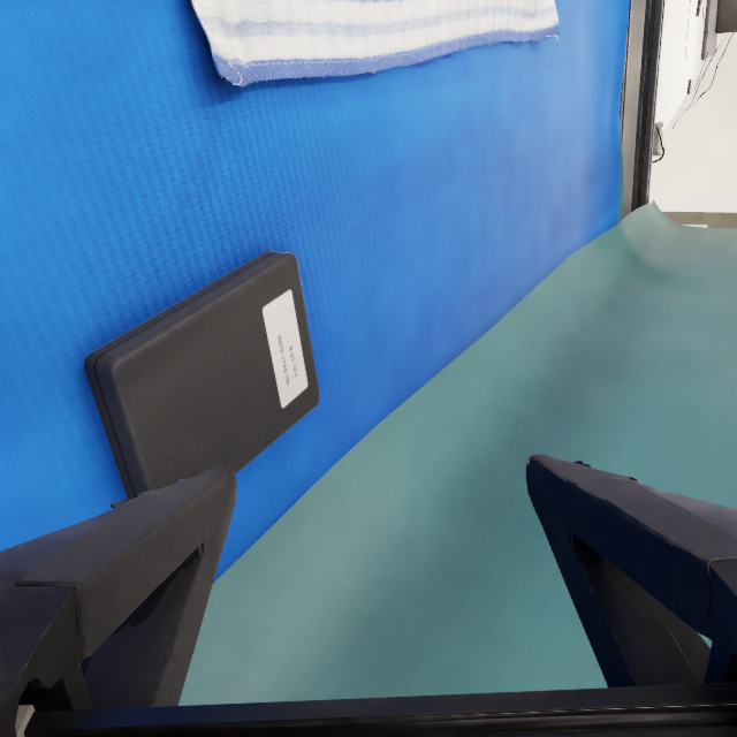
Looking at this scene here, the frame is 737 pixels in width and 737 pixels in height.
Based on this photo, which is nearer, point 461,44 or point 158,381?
point 158,381

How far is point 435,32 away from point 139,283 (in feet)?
0.768

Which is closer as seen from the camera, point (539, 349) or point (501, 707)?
point (501, 707)

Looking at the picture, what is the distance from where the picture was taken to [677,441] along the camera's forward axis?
0.457 meters

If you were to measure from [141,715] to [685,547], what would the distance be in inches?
2.89

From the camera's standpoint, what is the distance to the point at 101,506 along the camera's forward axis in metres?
0.235

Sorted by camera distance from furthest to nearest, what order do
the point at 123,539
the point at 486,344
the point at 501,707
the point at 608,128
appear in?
the point at 608,128
the point at 486,344
the point at 123,539
the point at 501,707

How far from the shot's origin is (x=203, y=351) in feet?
0.802

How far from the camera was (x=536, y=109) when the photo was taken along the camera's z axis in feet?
1.777

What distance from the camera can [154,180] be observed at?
0.234 meters

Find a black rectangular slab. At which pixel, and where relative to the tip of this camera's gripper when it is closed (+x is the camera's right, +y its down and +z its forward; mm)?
(198, 352), offset (-60, -30, 79)

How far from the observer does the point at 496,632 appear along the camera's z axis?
0.318 metres

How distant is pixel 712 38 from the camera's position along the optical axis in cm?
138.3

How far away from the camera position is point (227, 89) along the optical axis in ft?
0.841

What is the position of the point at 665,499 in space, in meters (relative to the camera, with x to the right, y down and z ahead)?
(0.049, 0.022, 0.121)

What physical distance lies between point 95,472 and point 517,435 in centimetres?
28.9

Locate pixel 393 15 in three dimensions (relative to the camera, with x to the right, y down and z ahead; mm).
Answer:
(12, -166, 341)

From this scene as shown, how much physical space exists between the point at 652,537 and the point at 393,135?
0.962ft
